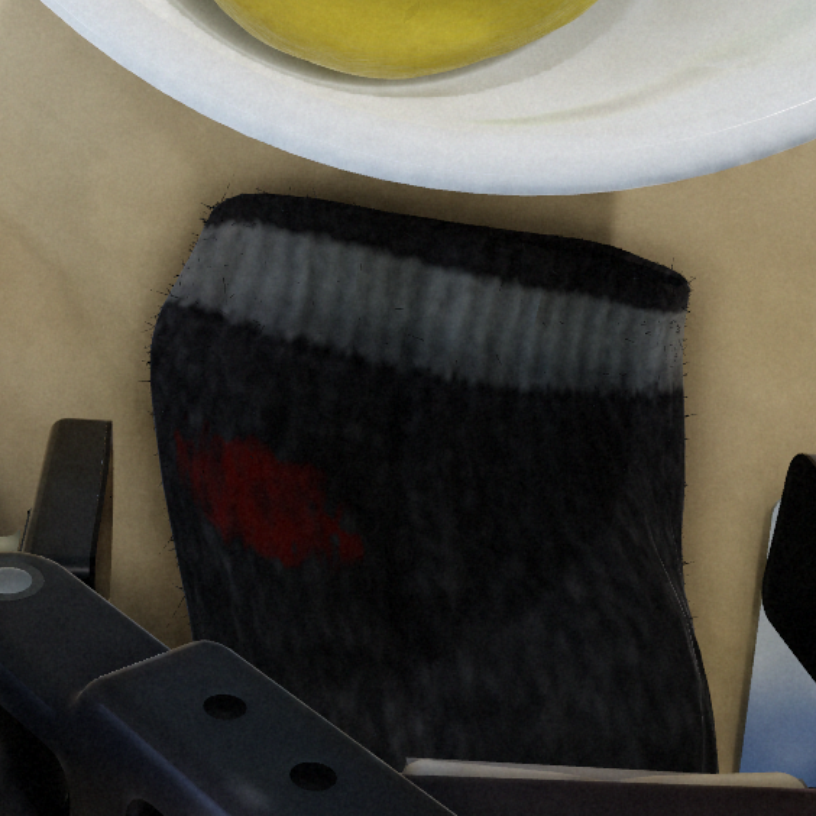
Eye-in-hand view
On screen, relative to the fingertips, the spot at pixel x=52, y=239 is higher.
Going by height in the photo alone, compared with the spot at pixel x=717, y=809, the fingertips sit higher.
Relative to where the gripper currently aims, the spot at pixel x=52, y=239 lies 0.05 m left and 0.02 m up.
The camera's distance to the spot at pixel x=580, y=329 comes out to 0.18 m.
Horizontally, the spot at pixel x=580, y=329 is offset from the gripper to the right.
